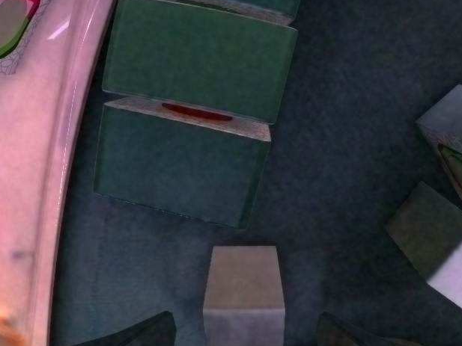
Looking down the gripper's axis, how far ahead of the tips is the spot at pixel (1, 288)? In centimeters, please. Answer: roughly 0.7 cm
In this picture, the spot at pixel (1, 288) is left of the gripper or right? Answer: left
